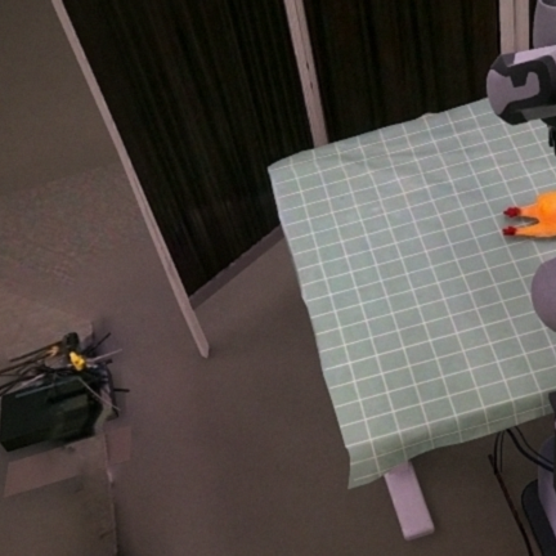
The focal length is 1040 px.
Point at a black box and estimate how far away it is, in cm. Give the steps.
Pixel: (64, 399)
Endpoints: (0, 424), (113, 389)
Apparent size = √((113 - 0)² + (424 - 389)²) = 118 px
Actual size ≈ 29.6 cm
Distance = focal length × actual size / apparent size = 1040 × 29.6 / 118 = 260.9 cm
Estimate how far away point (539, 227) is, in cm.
185.5
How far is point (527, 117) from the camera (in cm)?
143.5
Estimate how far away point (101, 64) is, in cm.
203.9
